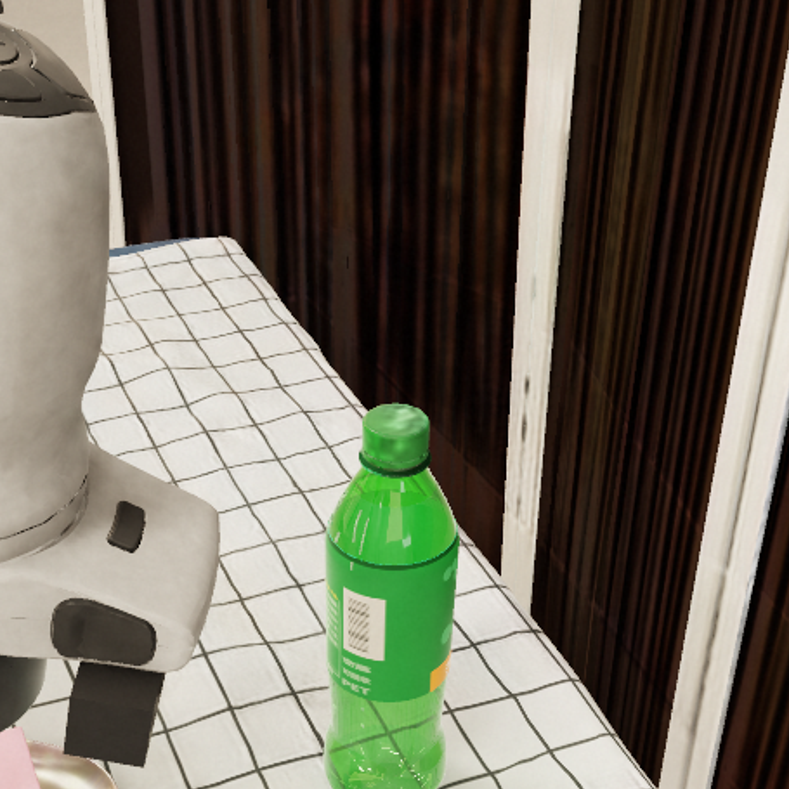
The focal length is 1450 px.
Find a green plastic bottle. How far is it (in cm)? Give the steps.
Pixel: (377, 713)
Edge pixels: (326, 635), (452, 636)
Apparent size = √((452 - 326)² + (636 - 635)²) = 126 px
Real size ≈ 6.0 cm
Depth = focal length · real size / apparent size = 1450 · 6.0 / 126 = 69.0 cm
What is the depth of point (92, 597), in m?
0.42
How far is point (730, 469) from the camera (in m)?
1.04
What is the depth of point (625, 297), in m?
1.28
